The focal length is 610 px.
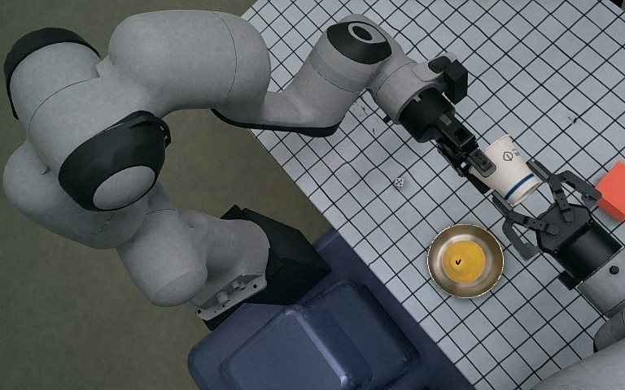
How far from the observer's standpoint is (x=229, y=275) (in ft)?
3.772

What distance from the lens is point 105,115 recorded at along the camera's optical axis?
23.41 inches

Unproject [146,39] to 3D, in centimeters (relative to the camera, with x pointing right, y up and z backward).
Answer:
(-16.4, 15.4, -59.9)

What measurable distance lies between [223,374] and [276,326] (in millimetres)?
194

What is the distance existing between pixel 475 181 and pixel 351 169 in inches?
13.59

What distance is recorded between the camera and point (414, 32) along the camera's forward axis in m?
1.237

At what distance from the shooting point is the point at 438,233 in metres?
1.144

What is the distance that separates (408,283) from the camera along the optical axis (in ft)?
3.748

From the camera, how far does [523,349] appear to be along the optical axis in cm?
105.9

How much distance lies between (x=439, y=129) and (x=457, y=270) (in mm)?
293

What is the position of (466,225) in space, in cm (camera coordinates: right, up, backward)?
(28.4, -5.6, -111.7)

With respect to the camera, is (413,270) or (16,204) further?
(413,270)

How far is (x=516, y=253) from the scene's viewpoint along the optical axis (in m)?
1.094

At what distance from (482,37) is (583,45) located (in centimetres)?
18.4

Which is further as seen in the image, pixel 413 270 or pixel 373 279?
pixel 373 279

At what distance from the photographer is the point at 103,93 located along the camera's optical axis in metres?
0.608

